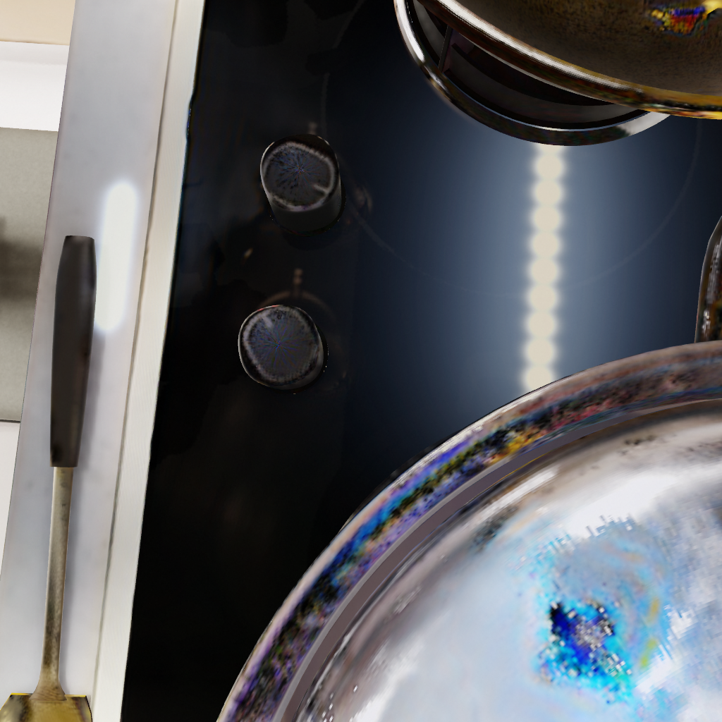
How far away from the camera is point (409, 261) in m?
0.371

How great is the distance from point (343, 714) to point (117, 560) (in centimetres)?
26.0

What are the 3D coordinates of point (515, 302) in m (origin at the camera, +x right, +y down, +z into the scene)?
(0.092, -0.035, 0.369)

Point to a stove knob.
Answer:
(311, 161)

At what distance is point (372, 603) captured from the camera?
0.146 meters

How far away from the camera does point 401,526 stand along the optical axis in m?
0.152

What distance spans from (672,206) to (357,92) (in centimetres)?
20.4

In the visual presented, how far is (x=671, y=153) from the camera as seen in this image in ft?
1.243

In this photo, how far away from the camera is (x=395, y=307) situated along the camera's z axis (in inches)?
14.50

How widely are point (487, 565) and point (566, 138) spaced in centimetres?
31.4

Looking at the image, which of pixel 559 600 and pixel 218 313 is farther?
pixel 218 313

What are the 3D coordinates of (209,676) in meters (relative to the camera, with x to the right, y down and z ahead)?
(-0.085, 0.176, 0.346)

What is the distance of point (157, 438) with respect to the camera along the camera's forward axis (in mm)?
359

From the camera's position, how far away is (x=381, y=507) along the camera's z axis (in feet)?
0.483

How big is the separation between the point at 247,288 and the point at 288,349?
6.5 cm

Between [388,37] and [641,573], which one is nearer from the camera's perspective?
[641,573]

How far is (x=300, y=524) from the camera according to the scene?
35.5 centimetres

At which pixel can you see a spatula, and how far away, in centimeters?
(27, 706), 35.0 centimeters

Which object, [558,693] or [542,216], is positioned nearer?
[558,693]
